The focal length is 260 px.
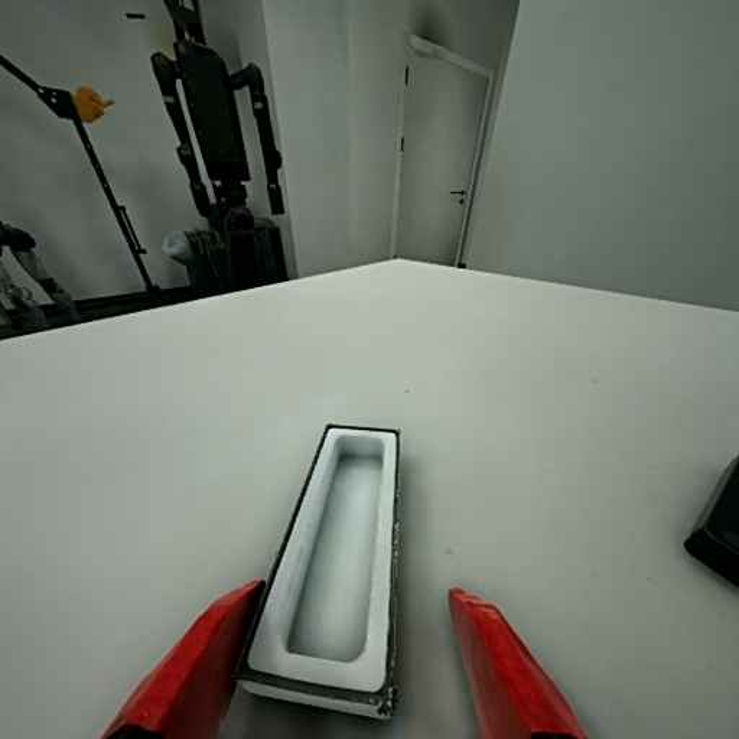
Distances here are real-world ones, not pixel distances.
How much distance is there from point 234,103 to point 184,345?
1.577m

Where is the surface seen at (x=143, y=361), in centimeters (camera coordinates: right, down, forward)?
(-23.6, -0.8, 27.1)

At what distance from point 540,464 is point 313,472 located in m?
0.141

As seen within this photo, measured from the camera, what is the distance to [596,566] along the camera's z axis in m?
0.119

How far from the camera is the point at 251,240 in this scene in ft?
4.820

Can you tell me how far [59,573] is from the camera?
0.116m

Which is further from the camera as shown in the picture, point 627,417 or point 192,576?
point 627,417

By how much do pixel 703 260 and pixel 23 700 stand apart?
3.662 feet

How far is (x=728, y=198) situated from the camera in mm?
568

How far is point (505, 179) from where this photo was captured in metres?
0.900

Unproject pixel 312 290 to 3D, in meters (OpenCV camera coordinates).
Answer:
(-0.108, -0.149, 0.494)

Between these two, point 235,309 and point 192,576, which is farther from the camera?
point 235,309

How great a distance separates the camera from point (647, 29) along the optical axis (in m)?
0.584

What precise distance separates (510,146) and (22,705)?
1287 mm

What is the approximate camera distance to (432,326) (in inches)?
13.79

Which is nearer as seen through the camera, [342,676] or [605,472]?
[342,676]

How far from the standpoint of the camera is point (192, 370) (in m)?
0.258
